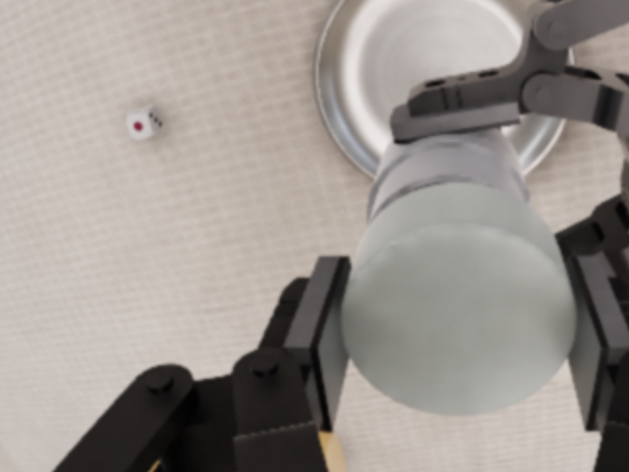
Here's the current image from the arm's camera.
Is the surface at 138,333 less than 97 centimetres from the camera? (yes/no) Yes
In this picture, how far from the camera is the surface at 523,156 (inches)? Approximately 12.2 inches
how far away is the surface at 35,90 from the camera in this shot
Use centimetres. Approximately 36.6 centimetres
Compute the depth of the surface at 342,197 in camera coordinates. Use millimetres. Approximately 355 millimetres
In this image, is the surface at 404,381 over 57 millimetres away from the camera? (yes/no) Yes
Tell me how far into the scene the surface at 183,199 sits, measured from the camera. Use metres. Approximately 0.379 metres
